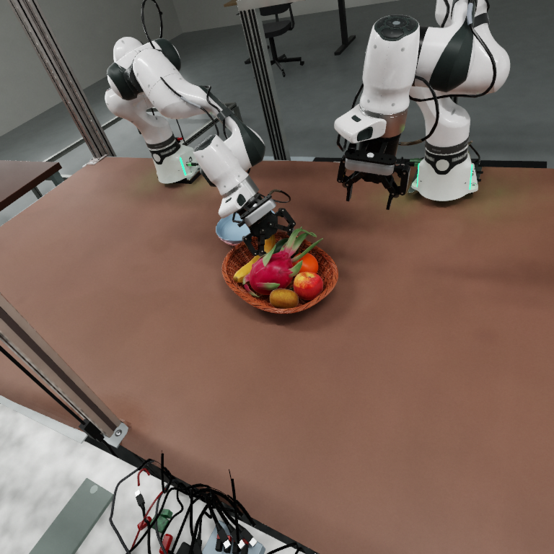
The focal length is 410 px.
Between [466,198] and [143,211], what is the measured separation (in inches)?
45.10

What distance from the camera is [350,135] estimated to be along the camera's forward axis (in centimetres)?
73.4

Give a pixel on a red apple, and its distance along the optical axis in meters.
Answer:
(306,280), 0.998 meters

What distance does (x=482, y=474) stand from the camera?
0.69 m

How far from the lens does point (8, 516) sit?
0.82 meters

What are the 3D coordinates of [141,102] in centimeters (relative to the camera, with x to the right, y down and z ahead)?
(-48.3, -62.3, 147.1)

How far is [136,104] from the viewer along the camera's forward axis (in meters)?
1.47

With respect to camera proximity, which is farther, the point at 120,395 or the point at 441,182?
the point at 441,182

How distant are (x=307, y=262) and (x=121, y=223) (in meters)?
0.86

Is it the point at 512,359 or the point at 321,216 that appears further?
the point at 321,216

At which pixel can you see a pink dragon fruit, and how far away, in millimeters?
[281, 268], 1016 millimeters

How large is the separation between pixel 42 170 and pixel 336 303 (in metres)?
1.90

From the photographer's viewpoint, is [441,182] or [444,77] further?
[441,182]

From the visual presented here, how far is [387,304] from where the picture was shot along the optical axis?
3.269ft

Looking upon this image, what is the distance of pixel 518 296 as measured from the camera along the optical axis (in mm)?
931

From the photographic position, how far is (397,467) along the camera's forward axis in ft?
2.37

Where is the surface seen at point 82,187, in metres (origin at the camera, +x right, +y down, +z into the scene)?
(-0.897, -0.414, 1.900)

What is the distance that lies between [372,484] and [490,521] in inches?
7.18

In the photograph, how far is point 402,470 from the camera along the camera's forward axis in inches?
28.18
